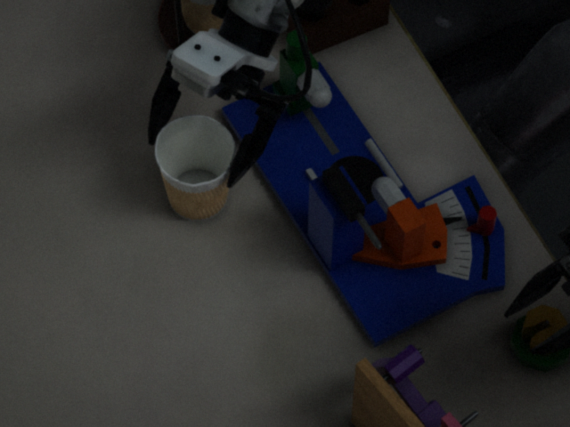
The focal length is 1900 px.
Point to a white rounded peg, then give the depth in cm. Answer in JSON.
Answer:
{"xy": [386, 189], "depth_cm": 166.3}

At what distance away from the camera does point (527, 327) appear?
5.398 feet

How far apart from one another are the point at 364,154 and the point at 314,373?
0.221m

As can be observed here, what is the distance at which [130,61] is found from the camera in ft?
5.981

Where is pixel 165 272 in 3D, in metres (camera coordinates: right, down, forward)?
(-0.108, 0.053, 1.712)

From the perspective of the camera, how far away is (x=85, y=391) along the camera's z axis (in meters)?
1.655

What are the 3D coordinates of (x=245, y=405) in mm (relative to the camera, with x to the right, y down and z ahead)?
(-34, 166, 1649)

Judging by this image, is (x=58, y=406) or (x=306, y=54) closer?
(x=306, y=54)

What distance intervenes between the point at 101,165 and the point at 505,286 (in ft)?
1.278

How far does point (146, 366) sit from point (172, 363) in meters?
0.023

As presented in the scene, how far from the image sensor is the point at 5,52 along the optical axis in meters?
1.828

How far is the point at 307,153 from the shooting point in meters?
1.759

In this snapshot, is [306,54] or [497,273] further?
[497,273]

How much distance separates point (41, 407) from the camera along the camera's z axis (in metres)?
1.648

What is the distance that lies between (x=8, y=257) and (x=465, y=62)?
1.048 metres

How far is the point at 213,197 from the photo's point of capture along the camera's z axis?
66.79 inches

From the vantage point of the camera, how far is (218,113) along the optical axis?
5.888 feet

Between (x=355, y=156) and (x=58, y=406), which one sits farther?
(x=355, y=156)
